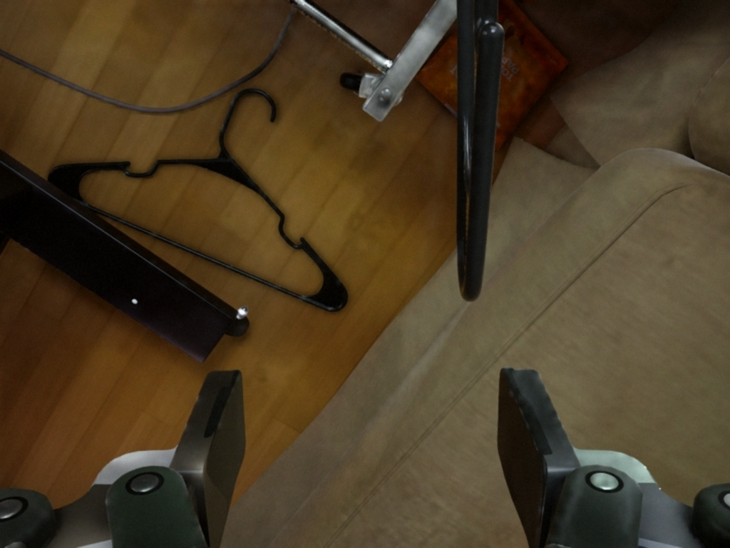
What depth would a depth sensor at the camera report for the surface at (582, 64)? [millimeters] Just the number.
854

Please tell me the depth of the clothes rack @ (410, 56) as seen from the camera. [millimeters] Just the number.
735

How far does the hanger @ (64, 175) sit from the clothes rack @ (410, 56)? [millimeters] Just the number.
473

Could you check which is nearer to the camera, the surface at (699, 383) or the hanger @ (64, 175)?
surface at (699, 383)

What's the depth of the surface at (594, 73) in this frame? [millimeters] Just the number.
813

